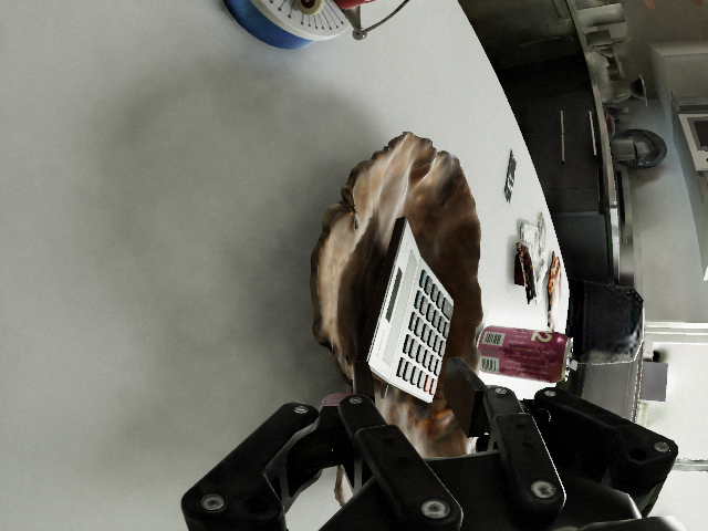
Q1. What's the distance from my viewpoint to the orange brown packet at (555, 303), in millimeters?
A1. Around 784 mm

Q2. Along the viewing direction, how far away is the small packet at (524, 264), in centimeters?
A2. Around 54.9 cm

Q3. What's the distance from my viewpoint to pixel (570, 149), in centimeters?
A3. Around 145.7 cm

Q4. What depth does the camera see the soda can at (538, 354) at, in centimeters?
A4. Around 38.6 cm

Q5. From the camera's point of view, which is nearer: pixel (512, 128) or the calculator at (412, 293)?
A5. The calculator at (412, 293)

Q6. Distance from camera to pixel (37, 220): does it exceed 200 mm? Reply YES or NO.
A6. NO

